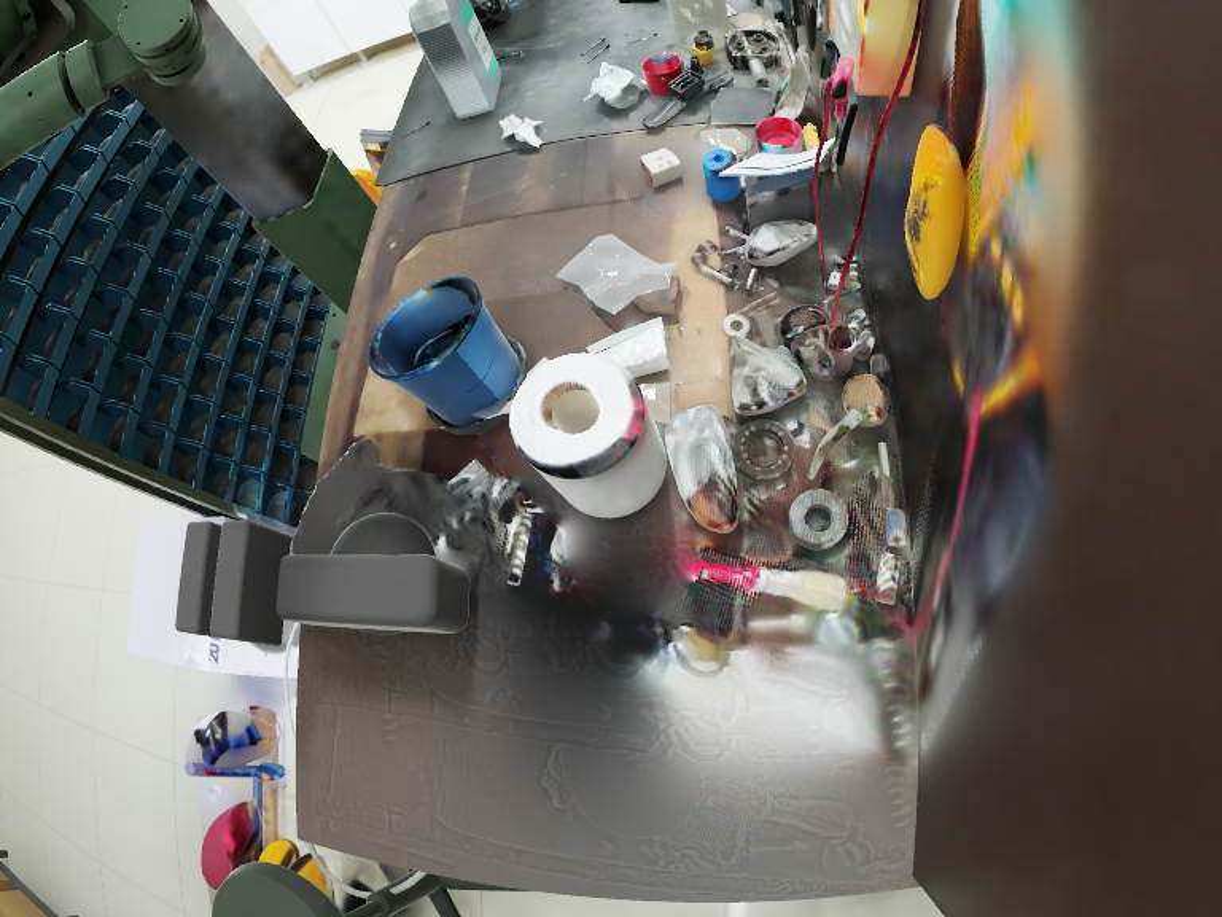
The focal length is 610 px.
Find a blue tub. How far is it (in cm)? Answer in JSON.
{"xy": [408, 347], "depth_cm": 56.4}
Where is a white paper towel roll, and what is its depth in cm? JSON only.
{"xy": [587, 424], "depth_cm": 50.1}
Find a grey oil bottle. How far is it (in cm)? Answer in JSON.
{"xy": [465, 45], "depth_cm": 65.6}
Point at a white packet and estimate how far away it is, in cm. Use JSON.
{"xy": [646, 347], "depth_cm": 54.7}
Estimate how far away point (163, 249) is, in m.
1.094
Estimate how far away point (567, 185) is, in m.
0.676
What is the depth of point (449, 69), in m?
0.683
